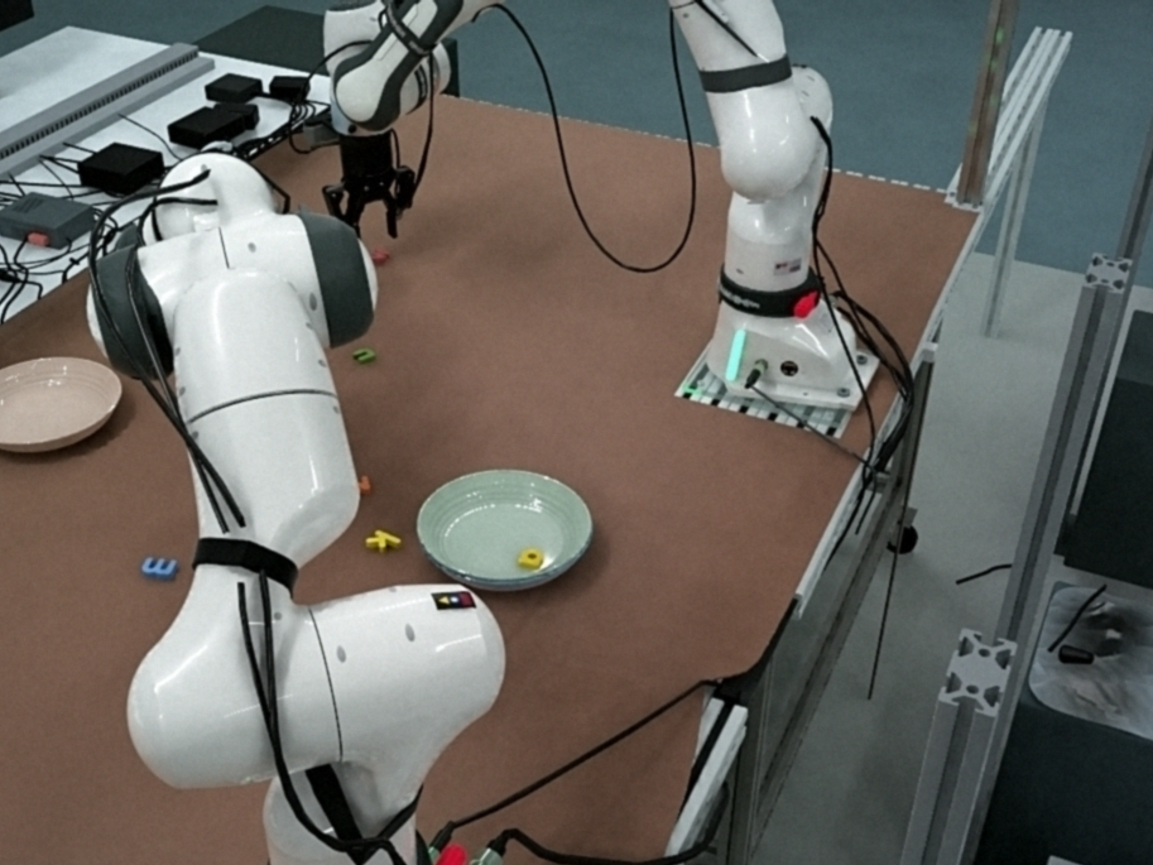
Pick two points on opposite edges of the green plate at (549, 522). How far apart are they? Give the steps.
Physical size ≈ 19.7 cm
Edges: (416, 525), (590, 525)
Apparent size = 590 - 416 = 174 px
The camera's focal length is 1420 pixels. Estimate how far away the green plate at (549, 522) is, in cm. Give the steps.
Depth = focal length * physical size / apparent size = 1420 * 19.7 / 174 = 160.8 cm
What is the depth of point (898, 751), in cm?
239.9
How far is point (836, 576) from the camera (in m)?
2.758
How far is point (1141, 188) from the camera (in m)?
2.389
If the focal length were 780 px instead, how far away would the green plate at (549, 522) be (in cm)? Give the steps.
Depth = focal length * physical size / apparent size = 780 * 19.7 / 174 = 88.3 cm
